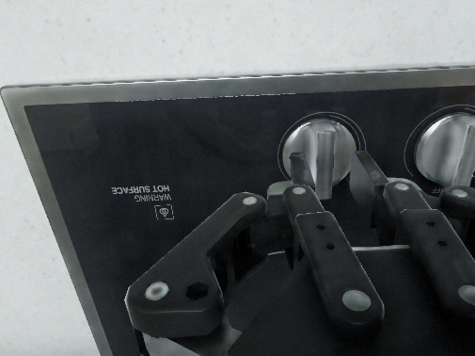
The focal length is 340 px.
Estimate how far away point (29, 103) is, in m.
0.18
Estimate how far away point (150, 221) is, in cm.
21.2
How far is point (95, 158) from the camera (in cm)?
19.2
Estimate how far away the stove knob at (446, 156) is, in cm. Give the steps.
Actual size ≈ 4.1 cm
Endpoints: (432, 181), (471, 114)
Size in the image = √((471 − 432)² + (181 − 114)²) = 78 px
Depth = focal length × actual size / size in the image = 340 × 4.1 / 78 = 17.9 cm
